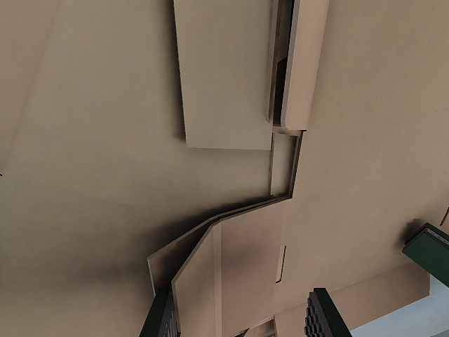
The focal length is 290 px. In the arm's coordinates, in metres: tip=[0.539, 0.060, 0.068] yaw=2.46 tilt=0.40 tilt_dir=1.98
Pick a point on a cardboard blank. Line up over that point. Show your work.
Cardboard blank: at (208, 81)
Going straight down, the gripper lands at: (221, 264)
Error right in the image ≈ -0.005 m
Error up in the image ≈ 0.091 m
Image right, in the arm's axes = (cos(yaw), sin(yaw)) = (cos(2.46), sin(2.46)) = (-0.777, 0.630)
Image up, in the arm's axes = (-sin(yaw), cos(yaw)) = (-0.630, -0.777)
Move = error right × image right + error up × image up = -0.005 × (-0.777, 0.630) + 0.091 × (-0.630, -0.777) = (-0.053, -0.074) m
Target = tip + move = (0.539, 0.060) + (-0.053, -0.074) = (0.486, -0.014) m
Length of the move = √((-0.053)² + (-0.074)²) = 0.091 m
Already lined up (within 0.02 m)? 0.091 ≥ 0.02, so no
